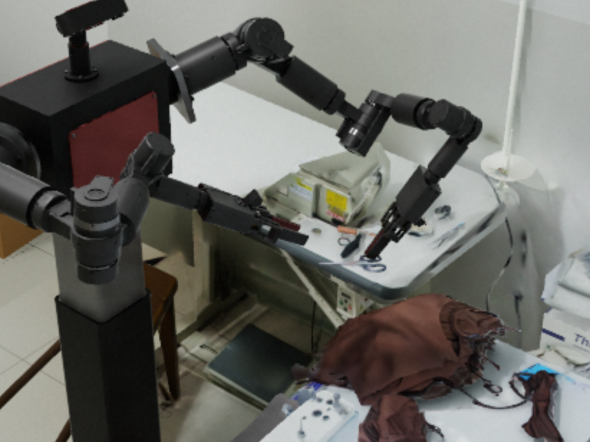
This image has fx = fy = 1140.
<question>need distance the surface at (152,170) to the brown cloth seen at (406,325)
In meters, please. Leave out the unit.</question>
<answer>0.61</answer>
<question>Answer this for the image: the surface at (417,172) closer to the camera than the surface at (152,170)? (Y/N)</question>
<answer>N</answer>
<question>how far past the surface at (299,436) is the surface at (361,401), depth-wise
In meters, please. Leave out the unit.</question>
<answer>0.40</answer>
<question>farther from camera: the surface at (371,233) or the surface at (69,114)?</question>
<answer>surface at (371,233)</answer>
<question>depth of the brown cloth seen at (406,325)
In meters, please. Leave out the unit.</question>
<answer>2.29</answer>
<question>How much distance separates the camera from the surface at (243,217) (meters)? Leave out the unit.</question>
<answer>2.16</answer>
